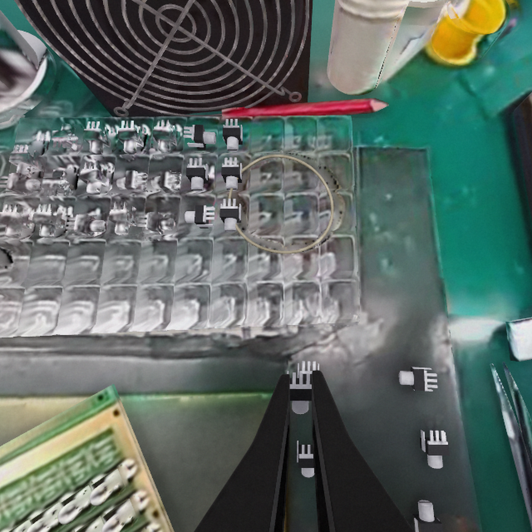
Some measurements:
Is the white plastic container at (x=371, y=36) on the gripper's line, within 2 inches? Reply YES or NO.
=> NO
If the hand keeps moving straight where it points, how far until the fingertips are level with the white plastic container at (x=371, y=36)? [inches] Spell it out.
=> Five inches
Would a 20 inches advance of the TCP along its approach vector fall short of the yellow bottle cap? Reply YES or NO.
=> NO
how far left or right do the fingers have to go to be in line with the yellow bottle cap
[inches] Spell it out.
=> Five inches to the right
